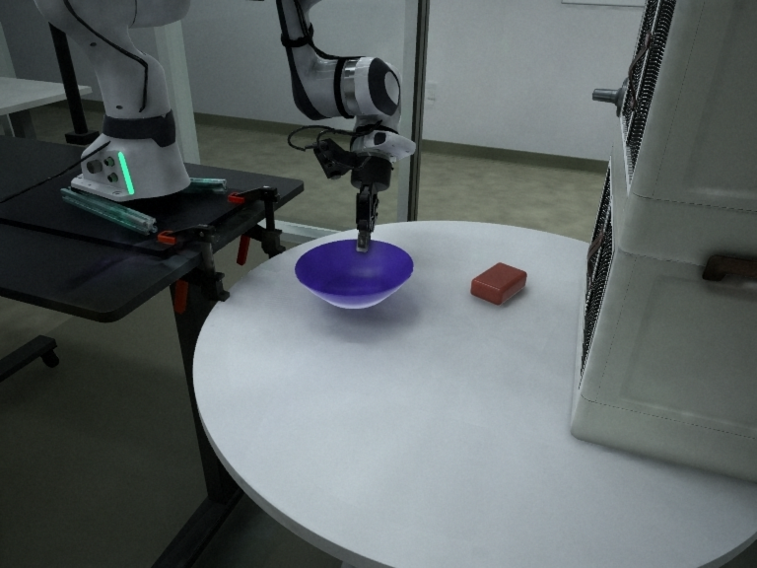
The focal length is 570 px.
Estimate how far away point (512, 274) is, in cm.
104.6
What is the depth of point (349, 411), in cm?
77.2
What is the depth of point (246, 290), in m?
1.047
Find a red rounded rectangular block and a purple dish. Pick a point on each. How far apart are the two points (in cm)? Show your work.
Red rounded rectangular block: pixel (493, 286), depth: about 100.7 cm
Purple dish: pixel (364, 279), depth: about 102.3 cm
Offset across the image: about 22.8 cm
Depth offset = 102.3 - 100.7 = 1.6 cm
Total distance = sqrt(offset across the image^2 + depth offset^2) = sqrt(22.8^2 + 1.6^2) = 22.9 cm
